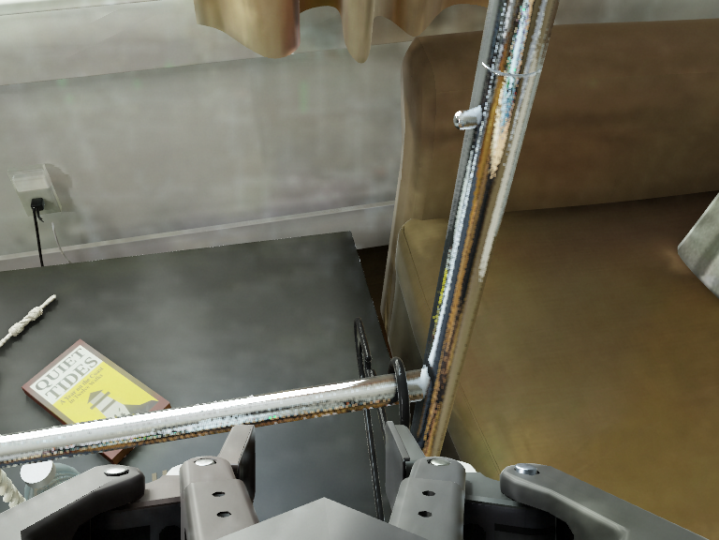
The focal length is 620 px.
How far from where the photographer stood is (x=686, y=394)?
91.0cm

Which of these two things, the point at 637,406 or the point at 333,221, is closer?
the point at 637,406

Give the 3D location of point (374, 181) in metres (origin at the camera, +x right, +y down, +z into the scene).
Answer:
(0.035, -0.225, 1.584)

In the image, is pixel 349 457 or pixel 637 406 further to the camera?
pixel 637 406

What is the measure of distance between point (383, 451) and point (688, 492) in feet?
1.24

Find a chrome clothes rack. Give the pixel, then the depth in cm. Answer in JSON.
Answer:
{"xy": [504, 72], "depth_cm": 23.9}

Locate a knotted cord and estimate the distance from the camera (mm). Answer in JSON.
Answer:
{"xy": [36, 312], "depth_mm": 944}

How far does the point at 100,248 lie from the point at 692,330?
4.151ft

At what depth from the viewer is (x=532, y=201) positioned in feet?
3.86

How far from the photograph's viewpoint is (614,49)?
1.05 m

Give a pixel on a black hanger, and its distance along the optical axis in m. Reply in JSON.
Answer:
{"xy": [402, 385], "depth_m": 0.399}

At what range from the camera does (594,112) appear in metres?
1.06

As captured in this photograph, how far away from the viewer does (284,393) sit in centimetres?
39.7

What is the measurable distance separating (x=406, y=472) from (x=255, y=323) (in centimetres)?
83.3

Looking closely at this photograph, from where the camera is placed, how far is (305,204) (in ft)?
5.20

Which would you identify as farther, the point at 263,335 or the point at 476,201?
the point at 263,335

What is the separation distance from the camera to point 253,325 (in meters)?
0.96

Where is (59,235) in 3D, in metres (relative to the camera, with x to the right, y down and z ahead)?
(-0.729, -0.083, 1.461)

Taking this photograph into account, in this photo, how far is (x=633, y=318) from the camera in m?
1.01

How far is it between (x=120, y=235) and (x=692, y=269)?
1229mm
